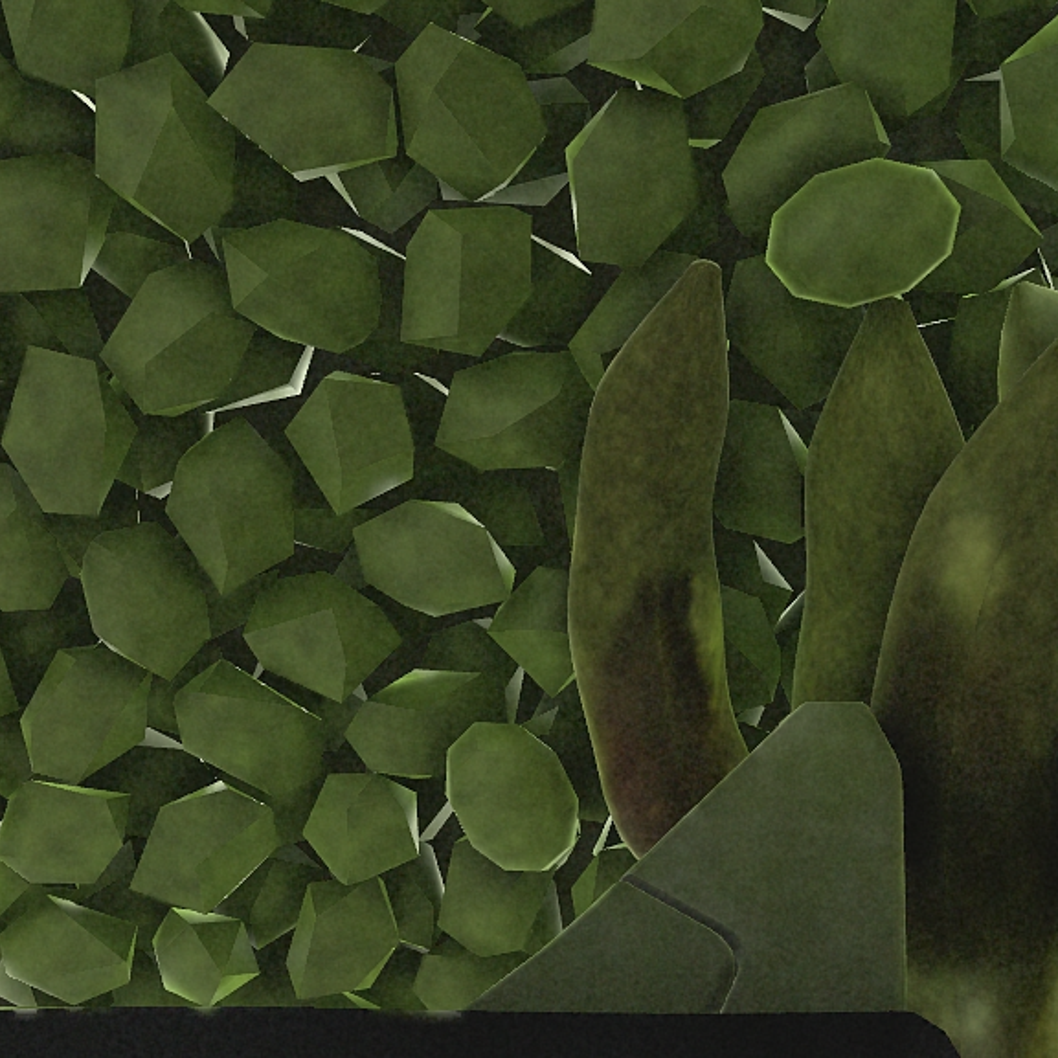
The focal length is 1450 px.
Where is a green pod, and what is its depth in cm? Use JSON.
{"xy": [680, 397], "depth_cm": 9.7}
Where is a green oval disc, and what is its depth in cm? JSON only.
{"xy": [891, 245], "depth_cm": 9.7}
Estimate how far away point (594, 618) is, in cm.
10.4
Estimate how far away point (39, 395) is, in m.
0.11
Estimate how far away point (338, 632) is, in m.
0.11
